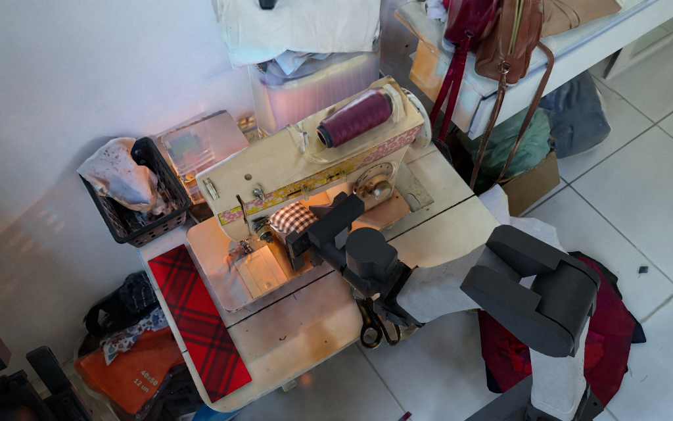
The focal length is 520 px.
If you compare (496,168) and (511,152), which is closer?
(511,152)

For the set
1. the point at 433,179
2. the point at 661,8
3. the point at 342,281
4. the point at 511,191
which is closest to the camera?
the point at 342,281

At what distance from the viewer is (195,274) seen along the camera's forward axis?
3.091 feet

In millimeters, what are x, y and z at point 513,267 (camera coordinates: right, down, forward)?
(200, 64, 588)

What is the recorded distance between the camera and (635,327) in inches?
61.16

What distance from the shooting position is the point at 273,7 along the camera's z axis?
2.716 feet

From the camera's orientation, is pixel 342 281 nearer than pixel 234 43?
No

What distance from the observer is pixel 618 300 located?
1557 millimetres

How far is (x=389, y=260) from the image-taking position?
71.2 cm

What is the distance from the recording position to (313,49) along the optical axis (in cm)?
81.7

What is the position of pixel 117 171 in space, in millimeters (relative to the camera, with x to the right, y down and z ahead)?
(-394, -70, 935)

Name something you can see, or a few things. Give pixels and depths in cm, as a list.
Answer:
- brown leather handbag [514, 56]: 95.8 cm
- white furniture [617, 30]: 115.7 cm
- red plaid fabric strip [178, 287]: 92.9 cm

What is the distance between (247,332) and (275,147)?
33.7 cm

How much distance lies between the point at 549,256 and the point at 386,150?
32.3cm

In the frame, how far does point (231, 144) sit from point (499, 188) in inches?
30.49

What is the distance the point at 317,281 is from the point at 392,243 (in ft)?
0.526

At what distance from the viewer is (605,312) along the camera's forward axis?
1.523 meters

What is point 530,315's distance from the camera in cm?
52.1
